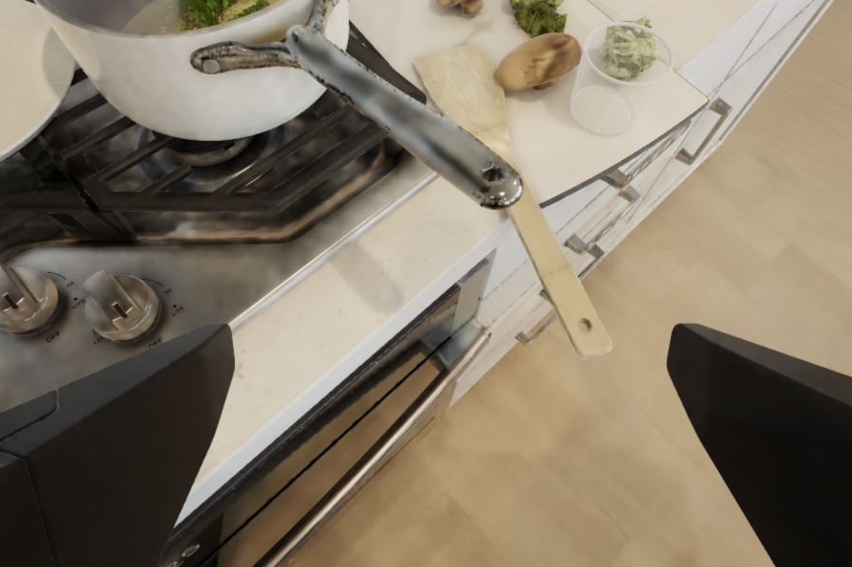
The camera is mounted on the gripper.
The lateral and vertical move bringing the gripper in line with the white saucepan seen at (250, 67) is 10.1 centimetres left and 4.9 centimetres up.
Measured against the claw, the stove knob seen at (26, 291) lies left.
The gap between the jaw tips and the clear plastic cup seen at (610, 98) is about 37.4 centimetres.
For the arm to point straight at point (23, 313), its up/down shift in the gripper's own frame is 9.9 centimetres down.
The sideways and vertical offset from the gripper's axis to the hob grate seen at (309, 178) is 8.0 centimetres left and 2.7 centimetres down.
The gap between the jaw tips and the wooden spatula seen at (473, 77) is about 42.1 centimetres.
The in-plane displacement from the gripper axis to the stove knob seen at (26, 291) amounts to 25.6 centimetres left and 8.8 centimetres down.
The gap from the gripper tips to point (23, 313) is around 35.2 centimetres.
